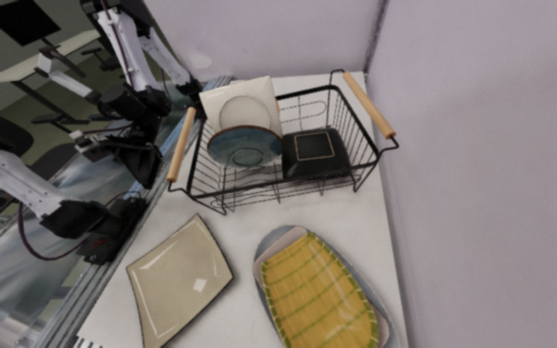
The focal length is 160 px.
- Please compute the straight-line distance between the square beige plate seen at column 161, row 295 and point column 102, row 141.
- 0.378 m
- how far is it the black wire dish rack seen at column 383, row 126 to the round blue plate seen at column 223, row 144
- 0.355 m
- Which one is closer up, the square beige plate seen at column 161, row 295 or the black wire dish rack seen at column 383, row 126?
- the black wire dish rack
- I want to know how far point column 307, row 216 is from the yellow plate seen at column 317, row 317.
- 0.210 m
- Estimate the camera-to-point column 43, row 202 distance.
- 0.377 m
